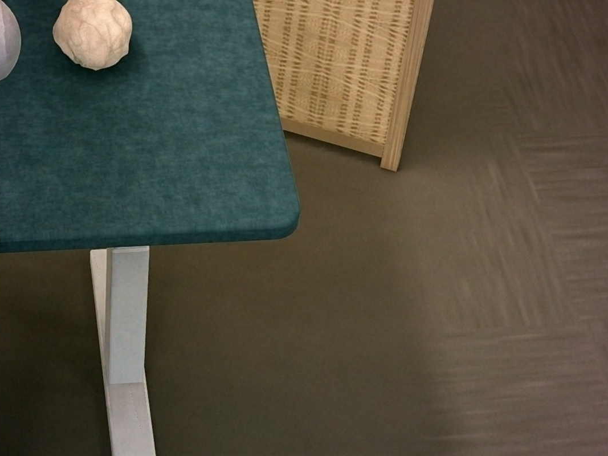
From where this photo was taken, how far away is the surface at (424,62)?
3.94m
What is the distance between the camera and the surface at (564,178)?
3.73m
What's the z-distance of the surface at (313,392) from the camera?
3.30m
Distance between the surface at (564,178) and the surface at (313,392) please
0.76m
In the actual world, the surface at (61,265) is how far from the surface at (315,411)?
0.55m
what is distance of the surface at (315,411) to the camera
3.27m
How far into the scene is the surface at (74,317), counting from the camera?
3.37m
